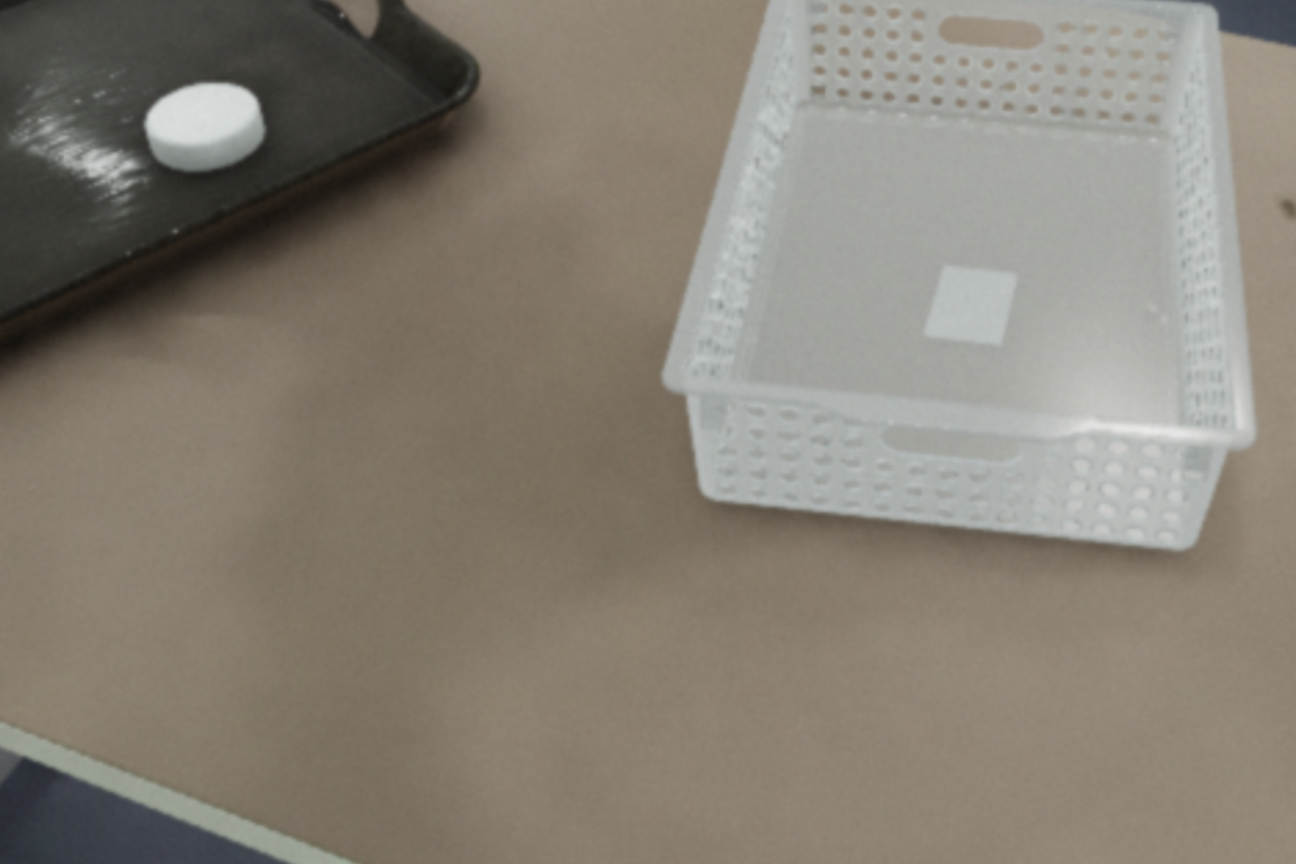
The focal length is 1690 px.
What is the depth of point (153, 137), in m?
0.804
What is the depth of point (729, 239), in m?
0.690
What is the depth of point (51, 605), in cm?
61.9
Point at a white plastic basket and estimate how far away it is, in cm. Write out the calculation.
Location: (879, 361)
Edge pixels: (706, 223), (1243, 281)
Size in the image = sqrt((1243 - 706)^2 + (281 - 223)^2) = 540 px
True size: about 21.2 cm
Depth = focal length * true size / size in the image = 1690 * 21.2 / 540 = 66.3 cm
